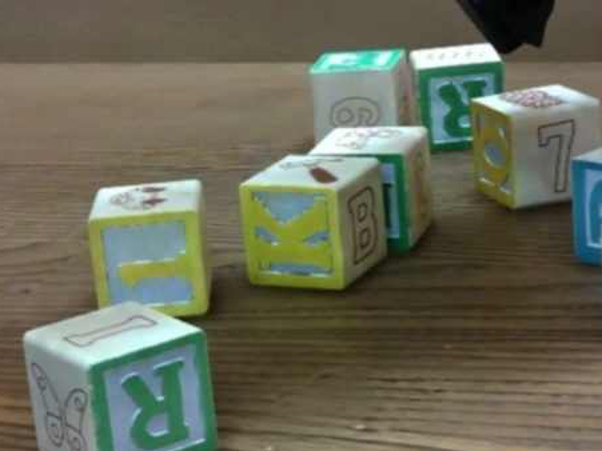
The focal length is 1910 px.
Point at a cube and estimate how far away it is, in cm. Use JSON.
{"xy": [170, 262], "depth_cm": 50.9}
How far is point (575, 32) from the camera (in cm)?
78.4
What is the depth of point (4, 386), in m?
0.478
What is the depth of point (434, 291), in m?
0.516
